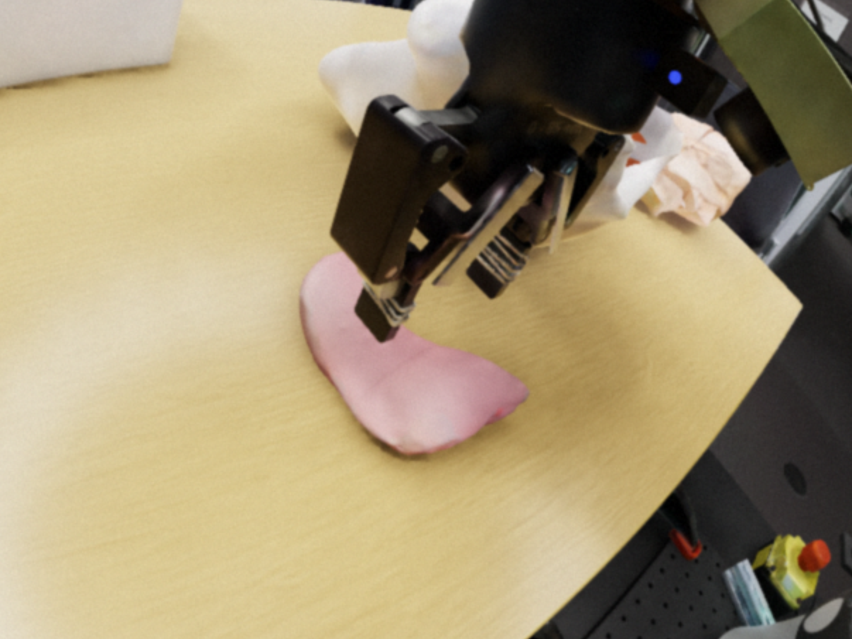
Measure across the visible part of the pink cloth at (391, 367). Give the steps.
Physical span: about 12.2 cm
Edge pixels: (299, 301), (478, 430)
Span in the image = sqrt((478 - 299)^2 + (430 - 301)^2) = 221 px
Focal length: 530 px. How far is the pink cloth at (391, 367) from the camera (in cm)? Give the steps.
Distance from the camera = focal length * physical span / span in the image = 530 * 12.2 / 221 = 29.3 cm
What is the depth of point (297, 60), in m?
0.588
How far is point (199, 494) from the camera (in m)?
0.224
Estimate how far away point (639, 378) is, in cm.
37.4
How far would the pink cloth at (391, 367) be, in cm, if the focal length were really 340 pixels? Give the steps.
Distance from the camera = focal length * physical span / span in the image = 340 * 12.2 / 221 = 18.8 cm
